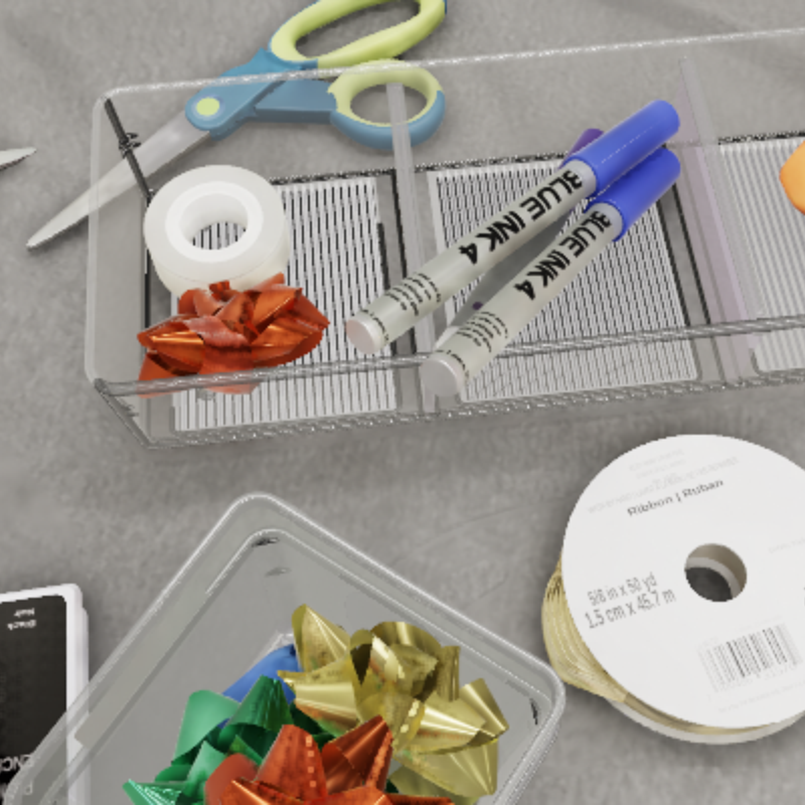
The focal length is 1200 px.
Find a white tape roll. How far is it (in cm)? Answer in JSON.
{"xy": [190, 212], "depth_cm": 45.9}
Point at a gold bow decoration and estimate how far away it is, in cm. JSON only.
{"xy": [389, 665], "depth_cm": 29.6}
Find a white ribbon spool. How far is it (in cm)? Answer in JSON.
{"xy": [707, 657], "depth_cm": 37.4}
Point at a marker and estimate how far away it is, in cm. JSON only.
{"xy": [397, 314], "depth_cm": 38.3}
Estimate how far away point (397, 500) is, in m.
0.423
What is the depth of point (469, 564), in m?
0.412
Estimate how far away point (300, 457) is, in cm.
43.2
